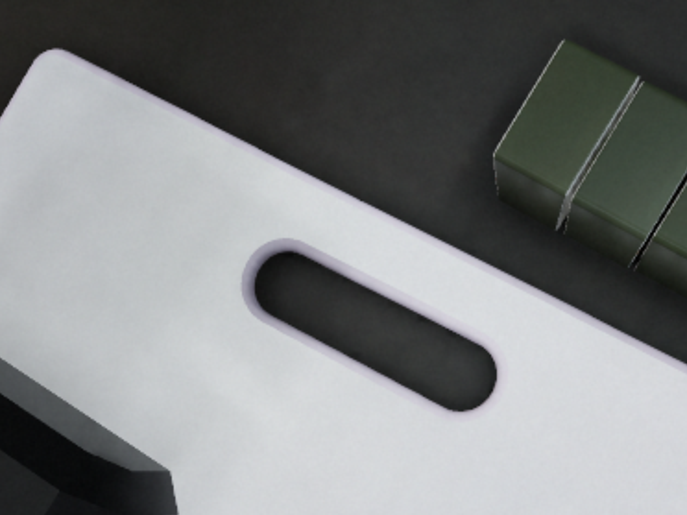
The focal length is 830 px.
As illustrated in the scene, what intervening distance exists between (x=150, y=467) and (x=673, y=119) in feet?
0.497

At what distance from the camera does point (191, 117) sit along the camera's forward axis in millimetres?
270

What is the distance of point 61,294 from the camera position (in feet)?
0.860

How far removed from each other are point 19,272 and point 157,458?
74mm

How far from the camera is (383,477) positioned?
0.752ft

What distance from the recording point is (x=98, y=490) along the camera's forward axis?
0.127 meters

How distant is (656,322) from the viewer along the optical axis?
233 millimetres

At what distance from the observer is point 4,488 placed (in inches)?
4.90

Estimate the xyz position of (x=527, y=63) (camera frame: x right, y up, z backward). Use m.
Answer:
(0.056, 0.058, -0.261)

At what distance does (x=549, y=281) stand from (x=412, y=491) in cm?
7.3

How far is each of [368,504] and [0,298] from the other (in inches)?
5.16

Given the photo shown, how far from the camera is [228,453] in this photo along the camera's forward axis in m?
0.239

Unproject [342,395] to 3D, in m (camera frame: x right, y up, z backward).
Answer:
(0.000, -0.040, -0.238)

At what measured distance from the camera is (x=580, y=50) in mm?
219

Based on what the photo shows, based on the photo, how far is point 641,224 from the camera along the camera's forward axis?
8.06 inches

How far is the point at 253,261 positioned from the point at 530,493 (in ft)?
0.347

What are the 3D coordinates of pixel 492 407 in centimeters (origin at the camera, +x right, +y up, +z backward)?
(4.2, -4.2, -22.9)
